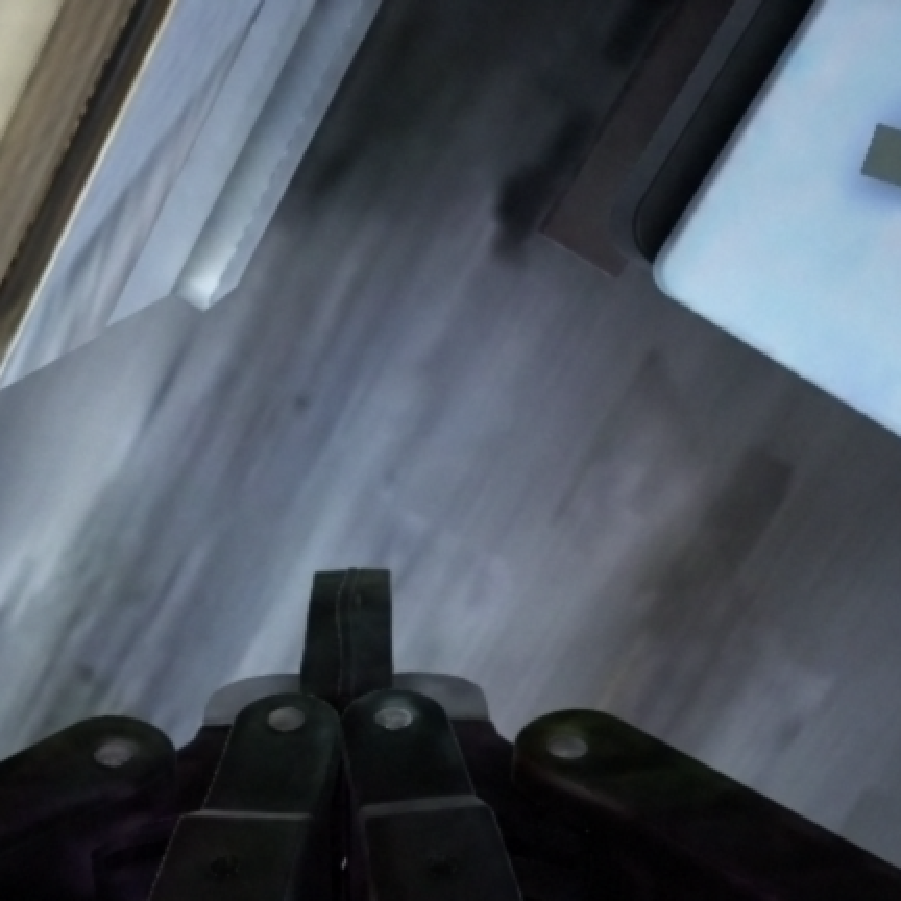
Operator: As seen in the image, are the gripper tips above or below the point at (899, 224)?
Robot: below
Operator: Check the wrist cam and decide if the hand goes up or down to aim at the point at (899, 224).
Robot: up
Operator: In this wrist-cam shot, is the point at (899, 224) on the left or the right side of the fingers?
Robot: right
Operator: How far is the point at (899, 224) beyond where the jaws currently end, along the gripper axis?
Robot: approximately 13.1 cm
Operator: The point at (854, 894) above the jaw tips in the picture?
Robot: no
